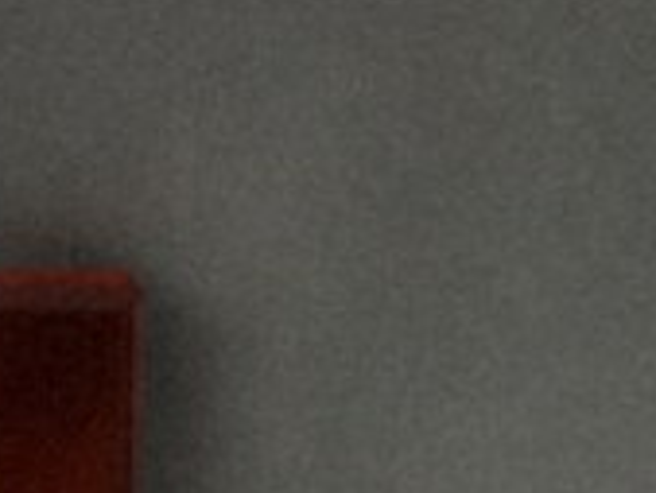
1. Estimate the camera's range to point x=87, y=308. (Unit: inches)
3.7
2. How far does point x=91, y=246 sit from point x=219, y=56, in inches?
1.1
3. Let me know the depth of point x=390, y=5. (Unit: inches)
4.3
